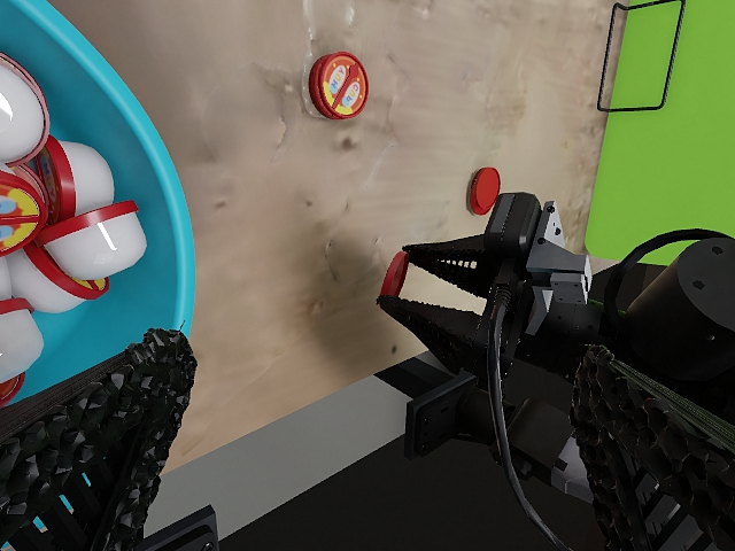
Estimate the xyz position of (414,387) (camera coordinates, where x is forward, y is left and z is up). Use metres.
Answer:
(0.642, -0.071, -0.171)

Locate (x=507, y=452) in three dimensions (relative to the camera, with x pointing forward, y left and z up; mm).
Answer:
(244, -81, -103)

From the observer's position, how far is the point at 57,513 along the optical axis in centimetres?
6.7

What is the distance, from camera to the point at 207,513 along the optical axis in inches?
14.33

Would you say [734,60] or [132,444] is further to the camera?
[734,60]

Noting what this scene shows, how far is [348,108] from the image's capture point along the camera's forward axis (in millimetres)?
351

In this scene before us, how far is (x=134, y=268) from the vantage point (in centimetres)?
24.8

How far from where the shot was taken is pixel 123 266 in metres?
0.22

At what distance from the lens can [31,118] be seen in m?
0.18

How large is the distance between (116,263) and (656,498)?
9.16 inches

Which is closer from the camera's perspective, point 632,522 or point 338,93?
point 632,522

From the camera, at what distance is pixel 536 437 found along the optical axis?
47.8 centimetres

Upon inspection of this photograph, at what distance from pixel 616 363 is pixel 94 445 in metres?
0.10

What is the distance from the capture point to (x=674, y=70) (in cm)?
63.1

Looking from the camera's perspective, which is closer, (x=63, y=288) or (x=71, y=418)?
(x=71, y=418)

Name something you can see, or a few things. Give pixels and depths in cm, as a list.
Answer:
- red lid [397,272]: 34.4 cm

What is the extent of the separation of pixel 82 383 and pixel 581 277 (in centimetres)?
20.5

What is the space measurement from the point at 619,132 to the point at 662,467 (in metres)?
0.78
